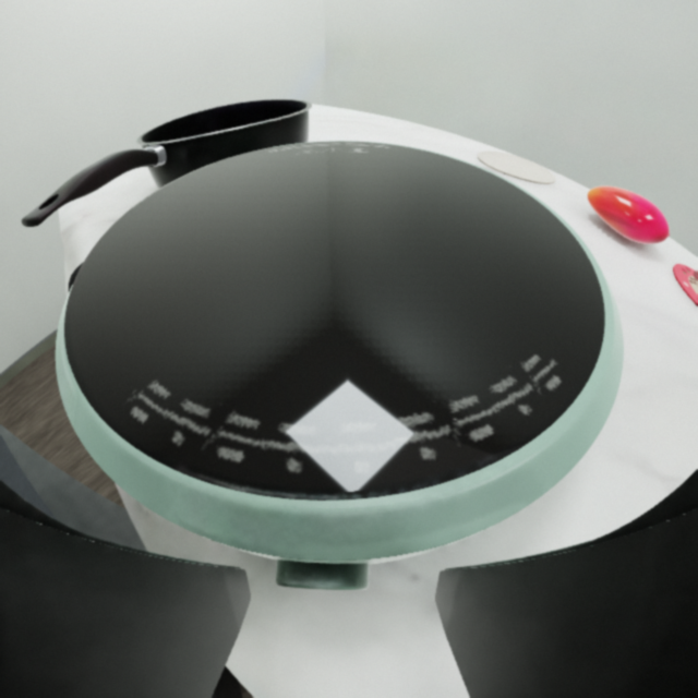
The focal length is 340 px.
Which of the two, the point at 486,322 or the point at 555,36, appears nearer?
the point at 486,322

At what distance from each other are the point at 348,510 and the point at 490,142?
55.92 inches

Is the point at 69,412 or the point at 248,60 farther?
the point at 248,60

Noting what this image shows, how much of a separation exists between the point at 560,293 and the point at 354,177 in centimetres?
12.2

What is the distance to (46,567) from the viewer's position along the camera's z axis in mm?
19

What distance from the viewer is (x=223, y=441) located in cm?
7.3

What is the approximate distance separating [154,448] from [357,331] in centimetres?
6.2

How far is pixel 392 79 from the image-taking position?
116.7cm

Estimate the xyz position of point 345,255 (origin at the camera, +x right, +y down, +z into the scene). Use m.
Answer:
(-0.001, -0.034, 0.120)

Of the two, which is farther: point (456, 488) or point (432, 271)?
point (432, 271)

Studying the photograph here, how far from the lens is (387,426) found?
7.7cm

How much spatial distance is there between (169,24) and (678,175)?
1.849 m

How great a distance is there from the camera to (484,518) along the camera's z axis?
0.220 ft

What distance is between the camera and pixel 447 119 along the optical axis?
1136mm

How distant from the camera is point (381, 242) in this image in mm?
126

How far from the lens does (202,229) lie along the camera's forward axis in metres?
0.136

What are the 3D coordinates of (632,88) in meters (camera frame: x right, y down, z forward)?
(0.877, -0.806, 0.572)
